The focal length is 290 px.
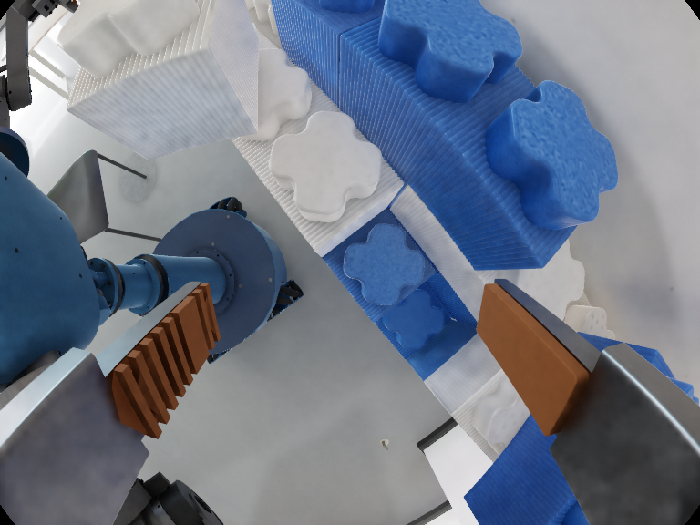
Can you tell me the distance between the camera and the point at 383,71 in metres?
0.233

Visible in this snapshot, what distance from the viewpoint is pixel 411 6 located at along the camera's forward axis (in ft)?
0.604

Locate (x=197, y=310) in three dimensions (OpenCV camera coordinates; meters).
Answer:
(-0.035, 0.011, 0.060)

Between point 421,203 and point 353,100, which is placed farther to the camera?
point 421,203

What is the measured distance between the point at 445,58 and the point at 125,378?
25.6 centimetres

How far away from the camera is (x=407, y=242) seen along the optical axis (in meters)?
0.531

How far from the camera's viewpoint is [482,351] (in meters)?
0.461

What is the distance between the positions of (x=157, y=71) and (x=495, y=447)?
592 mm

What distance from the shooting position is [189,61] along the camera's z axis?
157 mm

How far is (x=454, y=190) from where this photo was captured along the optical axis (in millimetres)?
287

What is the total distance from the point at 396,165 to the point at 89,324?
47.7 centimetres

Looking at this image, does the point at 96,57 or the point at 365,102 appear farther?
the point at 365,102

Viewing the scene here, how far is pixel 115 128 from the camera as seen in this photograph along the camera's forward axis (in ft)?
0.663

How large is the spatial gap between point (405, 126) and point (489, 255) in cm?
17.3

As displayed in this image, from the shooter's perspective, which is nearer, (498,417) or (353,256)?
(498,417)

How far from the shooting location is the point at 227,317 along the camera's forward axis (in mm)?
986

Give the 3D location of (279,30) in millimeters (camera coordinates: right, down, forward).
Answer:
(-103, -339, 326)
